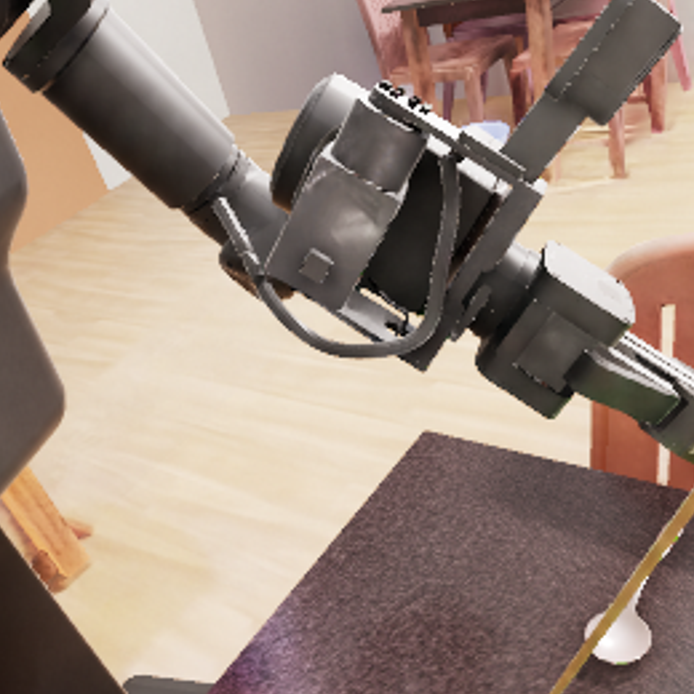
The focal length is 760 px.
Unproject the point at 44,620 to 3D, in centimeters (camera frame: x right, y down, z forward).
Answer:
(-32.3, 29.3, 75.4)

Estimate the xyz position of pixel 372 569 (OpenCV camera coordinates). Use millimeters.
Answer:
(23, 228, 735)

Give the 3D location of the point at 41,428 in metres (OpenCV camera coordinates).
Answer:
(-0.225, 0.064, 0.541)

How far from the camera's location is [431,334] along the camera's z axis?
36.5 centimetres

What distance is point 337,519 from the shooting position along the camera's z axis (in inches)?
71.52

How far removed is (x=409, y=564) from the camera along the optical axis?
730 millimetres

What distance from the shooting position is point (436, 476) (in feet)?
2.722

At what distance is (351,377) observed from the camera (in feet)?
7.636

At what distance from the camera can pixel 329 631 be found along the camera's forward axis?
0.683m

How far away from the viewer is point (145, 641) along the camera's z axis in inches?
63.90

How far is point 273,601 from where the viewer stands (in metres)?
1.638

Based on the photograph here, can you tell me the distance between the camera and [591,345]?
33.2 cm
